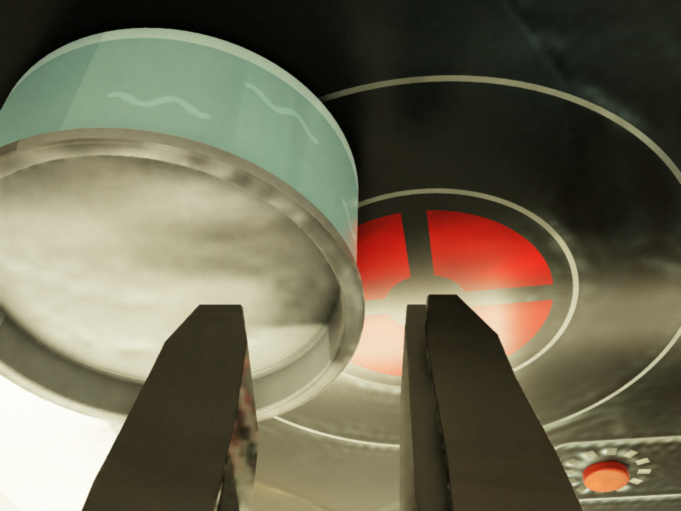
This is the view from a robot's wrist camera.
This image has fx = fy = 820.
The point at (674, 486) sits 0.214 m from the camera.
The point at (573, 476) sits 0.212 m from the camera.
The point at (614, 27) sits 0.122 m from the camera.
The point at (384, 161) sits 0.141 m from the camera.
